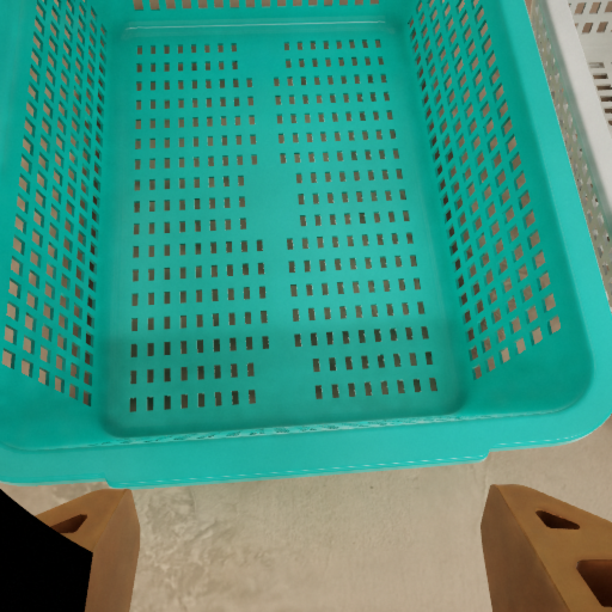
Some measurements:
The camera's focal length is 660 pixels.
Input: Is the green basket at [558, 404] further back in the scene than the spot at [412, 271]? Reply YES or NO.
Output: NO
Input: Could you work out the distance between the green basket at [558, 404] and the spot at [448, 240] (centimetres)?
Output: 14.1 centimetres
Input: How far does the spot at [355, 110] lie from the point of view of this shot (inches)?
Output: 17.0 inches
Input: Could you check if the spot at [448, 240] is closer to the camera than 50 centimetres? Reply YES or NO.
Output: YES
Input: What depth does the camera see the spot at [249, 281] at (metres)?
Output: 0.381 metres
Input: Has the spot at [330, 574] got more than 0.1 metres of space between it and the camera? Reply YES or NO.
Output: YES
